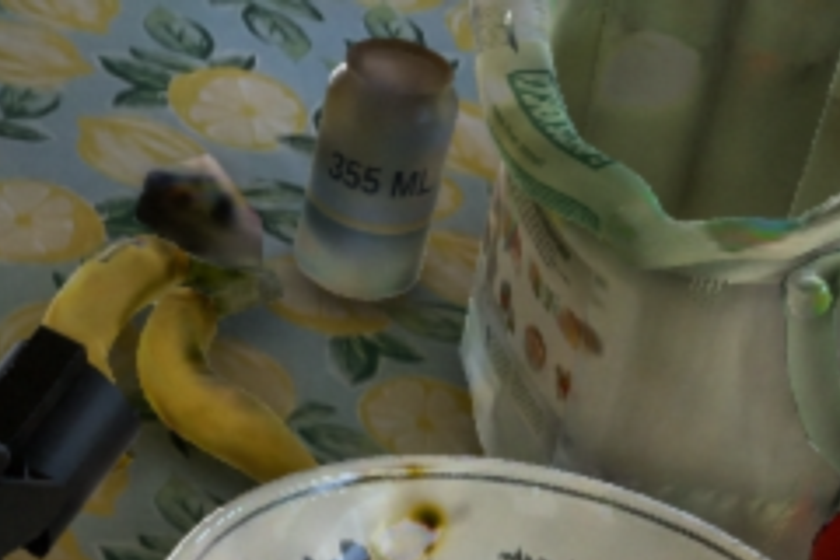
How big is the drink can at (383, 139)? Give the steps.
Physical size ≈ 13.1 cm
Edges: (348, 296), (406, 38)
Apparent size = √((406 - 348)² + (296 - 38)²) = 264 px
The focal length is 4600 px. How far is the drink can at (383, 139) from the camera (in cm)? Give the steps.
Depth = focal length × physical size / apparent size = 4600 × 13.1 / 264 = 228.3 cm
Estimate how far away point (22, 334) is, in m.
2.227
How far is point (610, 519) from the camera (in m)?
2.088
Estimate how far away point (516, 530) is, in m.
2.088
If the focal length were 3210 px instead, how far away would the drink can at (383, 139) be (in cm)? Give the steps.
Depth = focal length × physical size / apparent size = 3210 × 13.1 / 264 = 159.3 cm
